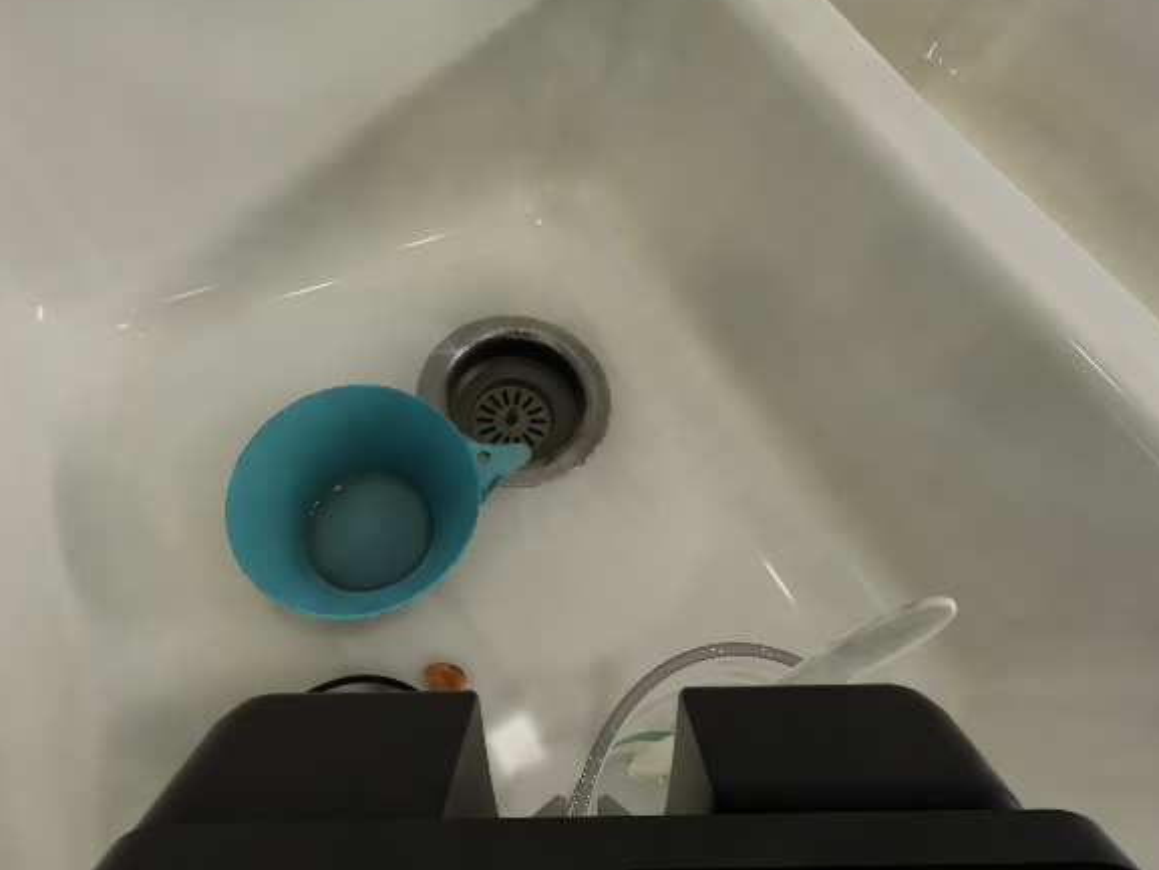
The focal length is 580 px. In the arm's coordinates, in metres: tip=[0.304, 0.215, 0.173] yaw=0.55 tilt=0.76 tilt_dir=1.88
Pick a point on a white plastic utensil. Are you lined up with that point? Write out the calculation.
White plastic utensil: at (848, 661)
Spot straight below the gripper: (511, 759)
Gap right in the picture ≈ 0.057 m
Gap up in the picture ≈ 0.030 m
Picture right, in the arm's axes = (cos(yaw), sin(yaw)) = (cos(0.55), sin(0.55)) = (0.853, 0.523)
Picture up, in the arm's axes = (-sin(yaw), cos(yaw)) = (-0.523, 0.853)
Move = gap right × picture right + gap up × picture up = 0.057 × (0.853, 0.523) + 0.030 × (-0.523, 0.853) = (0.033, 0.055) m
Goal = tip + move = (0.304, 0.215) + (0.033, 0.055) = (0.337, 0.270) m
Distance to move = √(0.033² + 0.055²) = 0.064 m
Lined up (within 0.02 m)? 0.064 ≥ 0.02, so no
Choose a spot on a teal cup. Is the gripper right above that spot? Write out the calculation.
Teal cup: at (320, 522)
Spot straight below the gripper: (511, 759)
Gap right in the picture ≈ -0.096 m
Gap up in the picture ≈ 0.100 m
Picture right, in the arm's axes = (cos(yaw), sin(yaw)) = (cos(0.55), sin(0.55)) = (0.853, 0.523)
Picture up, in the arm's axes = (-sin(yaw), cos(yaw)) = (-0.523, 0.853)
Move = gap right × picture right + gap up × picture up = -0.096 × (0.853, 0.523) + 0.100 × (-0.523, 0.853) = (-0.134, 0.035) m
Goal = tip + move = (0.304, 0.215) + (-0.134, 0.035) = (0.170, 0.250) m
Distance to move = √((-0.134)² + 0.035²) = 0.138 m
Lined up (within 0.02 m)? 0.138 ≥ 0.02, so no
